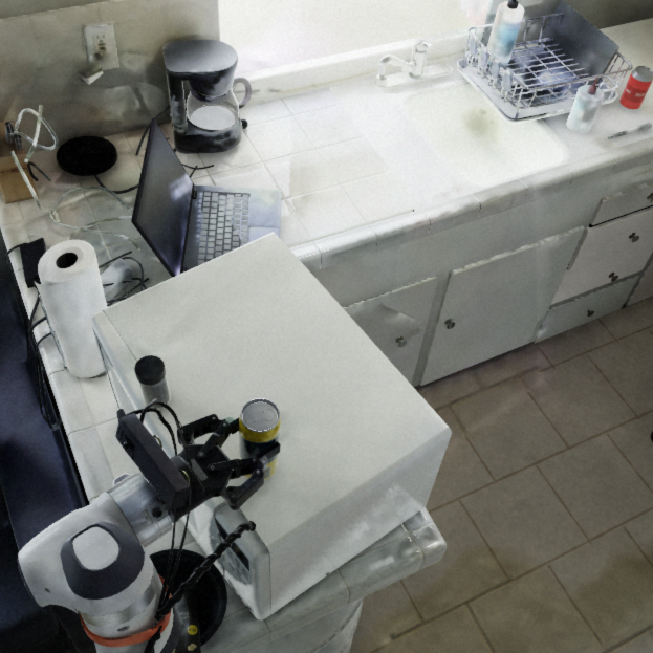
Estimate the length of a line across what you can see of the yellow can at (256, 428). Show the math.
Physical size ≈ 5.6 cm
Edges: (238, 428), (280, 428)
Apparent size = 280 - 238 = 42 px
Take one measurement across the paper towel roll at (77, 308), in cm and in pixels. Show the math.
Physical size ≈ 11.4 cm
Edges: (48, 315), (106, 302)
Apparent size = sqrt((106 - 48)^2 + (315 - 302)^2) = 59 px
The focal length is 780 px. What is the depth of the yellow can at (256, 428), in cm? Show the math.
Distance from the camera = focal length * physical size / apparent size = 780 * 5.6 / 42 = 104.0 cm
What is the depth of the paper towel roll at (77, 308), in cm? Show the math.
Distance from the camera = focal length * physical size / apparent size = 780 * 11.4 / 59 = 150.7 cm
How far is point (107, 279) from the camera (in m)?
1.733
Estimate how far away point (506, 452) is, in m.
2.660
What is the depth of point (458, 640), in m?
2.262
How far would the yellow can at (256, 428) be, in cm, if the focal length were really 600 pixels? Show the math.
Distance from the camera = focal length * physical size / apparent size = 600 * 5.6 / 42 = 80.0 cm
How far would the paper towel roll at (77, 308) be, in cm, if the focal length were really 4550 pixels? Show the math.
Distance from the camera = focal length * physical size / apparent size = 4550 * 11.4 / 59 = 879.2 cm
